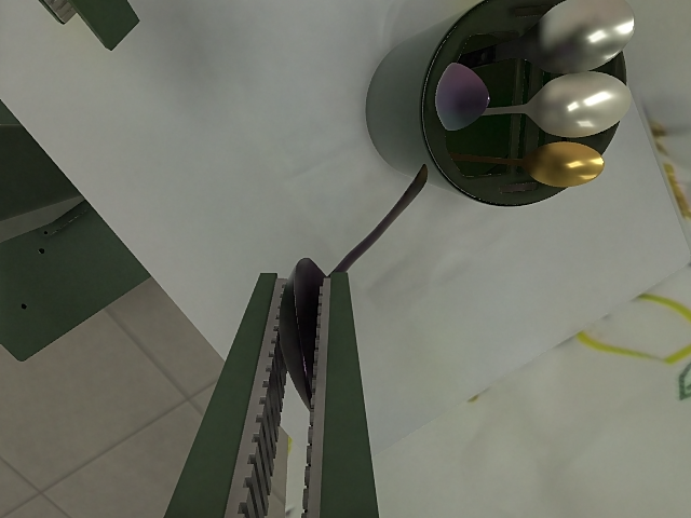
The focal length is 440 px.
3D dist the silver spoon seen at (595, 101) to point (30, 299): 107.1cm
the silver spoon seen at (595, 101) depth value: 26.0cm
camera distance difference the gold spoon seen at (556, 158) vs point (382, 229): 9.7cm
point (371, 485) distance from lens: 7.3cm
est. distance the gold spoon seen at (556, 158) to point (184, 502): 27.7cm
point (320, 502) → point (371, 485) length: 0.9cm
